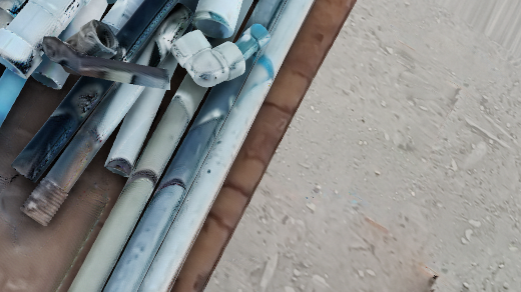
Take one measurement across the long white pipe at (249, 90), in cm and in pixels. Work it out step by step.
True size ≈ 2.1 cm
Edges: (242, 87), (264, 98)
Size in the image = √((264 − 242)² + (98 − 87)²) = 25 px
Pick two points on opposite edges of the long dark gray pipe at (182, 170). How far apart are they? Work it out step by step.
True size ≈ 2.3 cm
Edges: (170, 165), (195, 177)
Size in the image = √((195 − 170)² + (177 − 165)²) = 28 px
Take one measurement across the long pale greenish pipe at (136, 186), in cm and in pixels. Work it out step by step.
True size ≈ 2.1 cm
Edges: (127, 181), (151, 194)
Size in the image = √((151 − 127)² + (194 − 181)²) = 27 px
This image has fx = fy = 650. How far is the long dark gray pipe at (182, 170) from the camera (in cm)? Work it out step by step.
Depth = focal length × true size ÷ size in the image = 650 × 2.3 ÷ 28 = 53.4 cm
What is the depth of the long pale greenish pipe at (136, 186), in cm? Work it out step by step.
Depth = focal length × true size ÷ size in the image = 650 × 2.1 ÷ 27 = 50.6 cm
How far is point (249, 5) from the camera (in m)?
0.59
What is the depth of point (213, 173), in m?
0.53
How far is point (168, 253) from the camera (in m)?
0.50
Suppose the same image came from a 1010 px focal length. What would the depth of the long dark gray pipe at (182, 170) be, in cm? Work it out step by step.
Depth = focal length × true size ÷ size in the image = 1010 × 2.3 ÷ 28 = 83.0 cm
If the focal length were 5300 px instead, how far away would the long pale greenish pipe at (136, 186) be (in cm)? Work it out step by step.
Depth = focal length × true size ÷ size in the image = 5300 × 2.1 ÷ 27 = 412.2 cm
